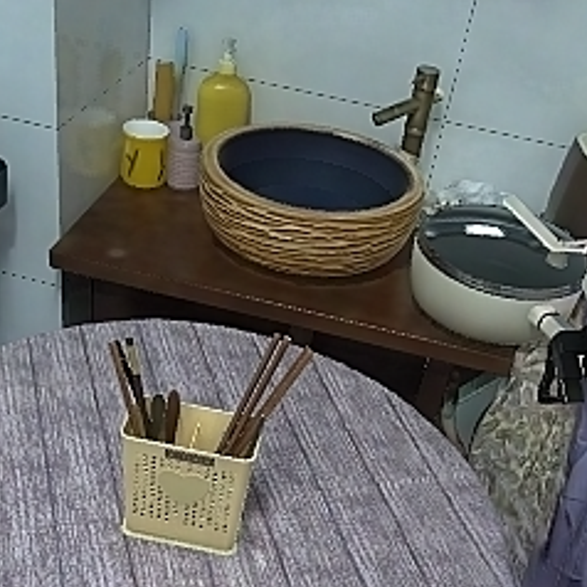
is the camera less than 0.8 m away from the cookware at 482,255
no
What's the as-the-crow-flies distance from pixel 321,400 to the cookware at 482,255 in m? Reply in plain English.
That's roughly 0.37 m.
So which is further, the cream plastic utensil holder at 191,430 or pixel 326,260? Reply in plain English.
Pixel 326,260, by depth.
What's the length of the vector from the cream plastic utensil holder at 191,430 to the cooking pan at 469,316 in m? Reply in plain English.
I'd say 0.59 m.
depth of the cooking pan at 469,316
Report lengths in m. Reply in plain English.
Depth: 1.41 m.
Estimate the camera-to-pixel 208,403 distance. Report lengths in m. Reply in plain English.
Roughly 1.23 m.
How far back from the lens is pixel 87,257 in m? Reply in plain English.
Around 1.52 m.
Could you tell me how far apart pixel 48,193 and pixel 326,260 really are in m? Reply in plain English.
roughly 0.50 m
